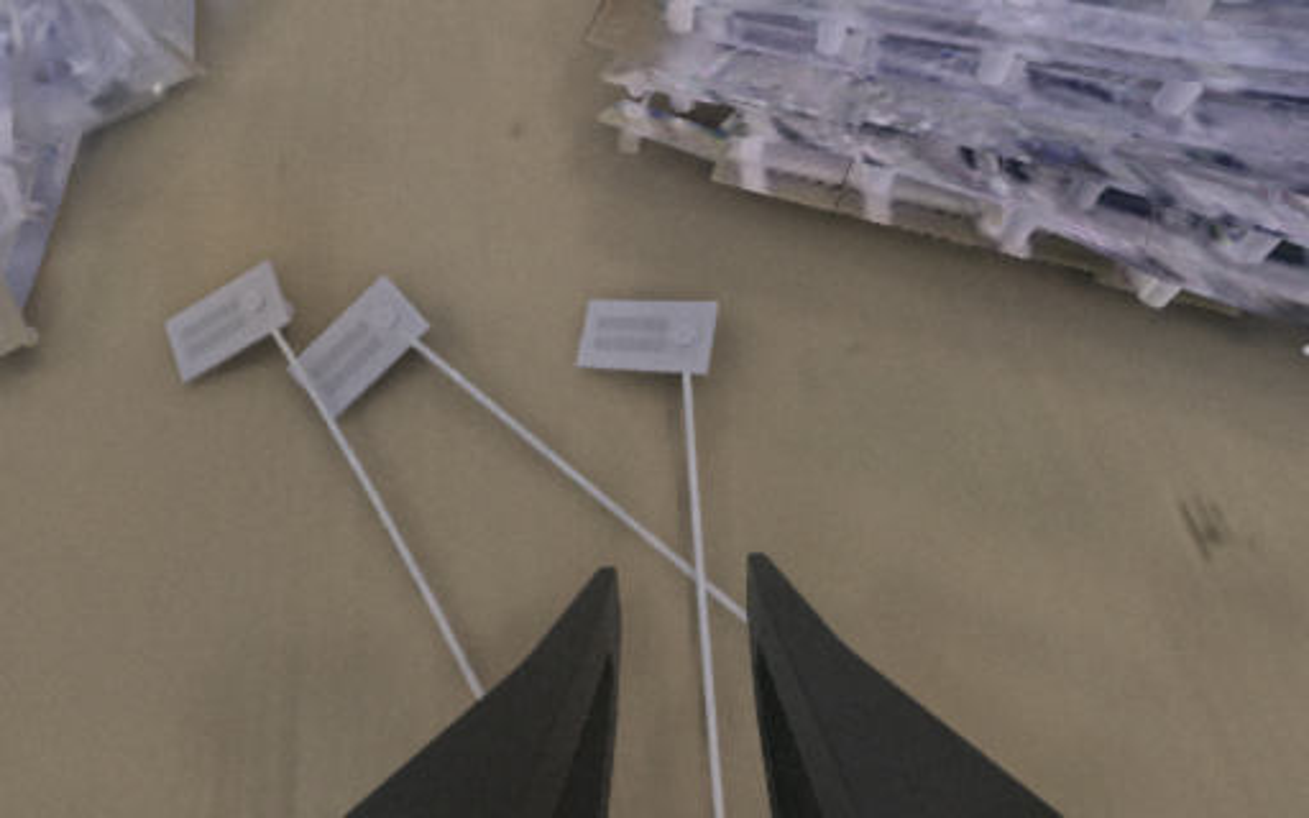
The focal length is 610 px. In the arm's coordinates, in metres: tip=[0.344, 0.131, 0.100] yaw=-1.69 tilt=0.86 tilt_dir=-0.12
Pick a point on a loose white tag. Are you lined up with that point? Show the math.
Loose white tag: at (650, 346)
Where the gripper would land if it went straight down: (684, 603)
Offset right in the picture ≈ -0.007 m
Offset up in the picture ≈ 0.067 m
Picture right, in the arm's axes = (cos(yaw), sin(yaw)) = (cos(-1.69), sin(-1.69)) = (-0.119, -0.993)
Picture up, in the arm's axes = (-sin(yaw), cos(yaw)) = (0.993, -0.119)
Move = offset right · picture right + offset up · picture up = -0.007 · (-0.119, -0.993) + 0.067 · (0.993, -0.119) = (0.067, -0.001) m
New position = tip + move = (0.344, 0.131) + (0.067, -0.001) = (0.411, 0.130) m
Length of the move = √(0.067² + (-0.001)²) = 0.067 m
Lined up (within 0.02 m)? 0.067 ≥ 0.02, so no
